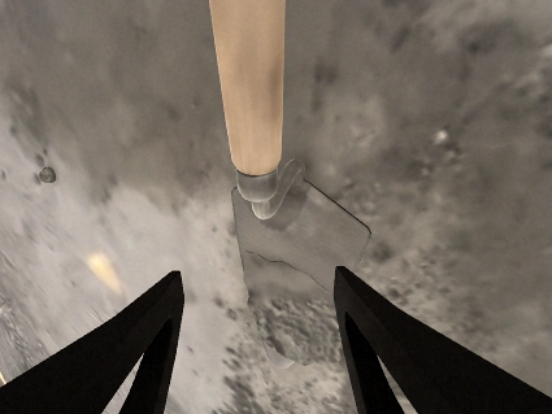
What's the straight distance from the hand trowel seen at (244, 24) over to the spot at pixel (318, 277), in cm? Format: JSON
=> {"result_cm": 19.2}
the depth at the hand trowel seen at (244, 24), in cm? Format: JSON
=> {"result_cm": 10.8}
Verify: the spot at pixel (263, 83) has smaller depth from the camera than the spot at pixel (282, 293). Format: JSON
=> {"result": true}
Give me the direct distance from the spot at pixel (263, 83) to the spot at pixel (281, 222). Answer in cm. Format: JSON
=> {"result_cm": 13.8}
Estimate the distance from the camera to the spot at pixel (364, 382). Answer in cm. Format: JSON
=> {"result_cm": 9.4}
